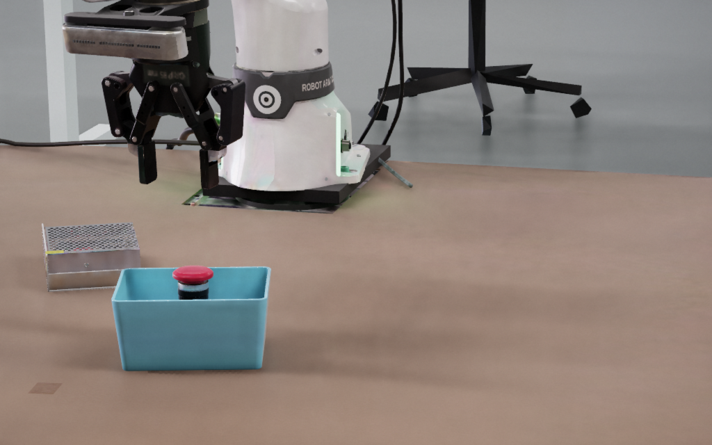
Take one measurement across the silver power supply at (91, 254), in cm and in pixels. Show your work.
Physical size ~ 9.9 cm
Edge pixels: (43, 257), (139, 252)
Size in pixels = sqrt((139 - 43)**2 + (257 - 252)**2) = 96 px
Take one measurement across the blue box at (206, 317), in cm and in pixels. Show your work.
Physical size ~ 14.0 cm
Edge pixels: (114, 319), (266, 317)
Size in pixels = sqrt((266 - 114)**2 + (319 - 317)**2) = 152 px
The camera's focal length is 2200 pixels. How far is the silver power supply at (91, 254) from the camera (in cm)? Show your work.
Depth = focal length * physical size / size in pixels = 2200 * 9.9 / 96 = 226.9 cm
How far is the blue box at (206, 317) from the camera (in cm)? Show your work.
Depth = focal length * physical size / size in pixels = 2200 * 14.0 / 152 = 202.6 cm
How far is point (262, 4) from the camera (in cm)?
255.6
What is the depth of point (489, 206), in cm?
260.2
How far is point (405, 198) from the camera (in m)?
2.641
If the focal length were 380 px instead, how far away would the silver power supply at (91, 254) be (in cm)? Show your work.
Depth = focal length * physical size / size in pixels = 380 * 9.9 / 96 = 39.2 cm
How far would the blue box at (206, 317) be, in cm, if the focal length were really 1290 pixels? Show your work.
Depth = focal length * physical size / size in pixels = 1290 * 14.0 / 152 = 118.8 cm
